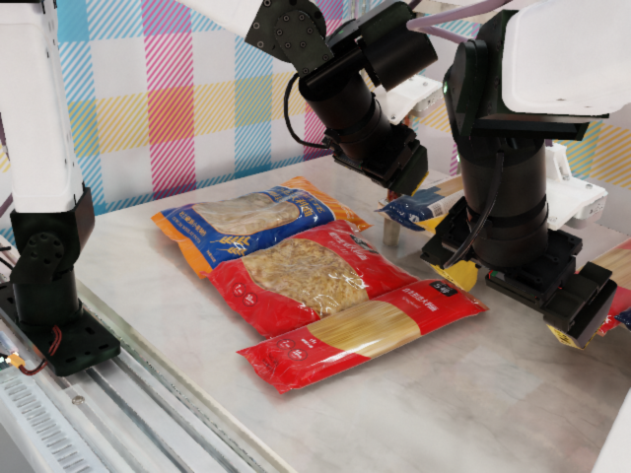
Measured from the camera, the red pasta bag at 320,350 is 70.0 centimeters away.
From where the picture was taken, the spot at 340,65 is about 62.2 centimeters away.
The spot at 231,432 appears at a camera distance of 65.0 centimeters.
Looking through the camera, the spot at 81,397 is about 64.7 centimeters away.
